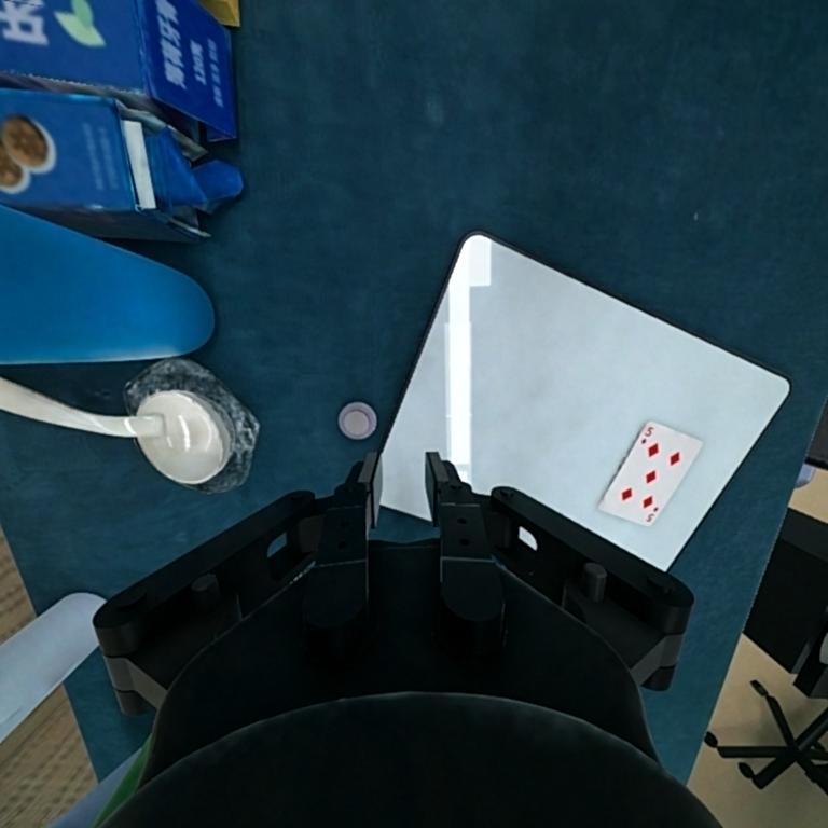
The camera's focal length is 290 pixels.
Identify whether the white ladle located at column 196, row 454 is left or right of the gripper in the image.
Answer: left
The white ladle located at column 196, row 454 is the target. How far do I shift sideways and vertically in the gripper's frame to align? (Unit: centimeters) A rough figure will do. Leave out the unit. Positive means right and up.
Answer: (-16, -2)
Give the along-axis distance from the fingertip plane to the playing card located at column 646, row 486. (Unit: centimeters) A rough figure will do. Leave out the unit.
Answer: 8
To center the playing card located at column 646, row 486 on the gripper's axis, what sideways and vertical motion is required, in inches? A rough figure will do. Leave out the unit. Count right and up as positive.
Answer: (8, -2)
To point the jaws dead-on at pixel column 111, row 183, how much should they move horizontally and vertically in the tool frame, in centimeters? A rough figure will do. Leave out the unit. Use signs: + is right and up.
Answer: (-15, 15)
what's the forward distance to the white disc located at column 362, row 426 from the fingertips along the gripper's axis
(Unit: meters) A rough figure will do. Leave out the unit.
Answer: 0.08
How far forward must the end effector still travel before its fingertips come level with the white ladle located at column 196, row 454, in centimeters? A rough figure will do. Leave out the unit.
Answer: 8
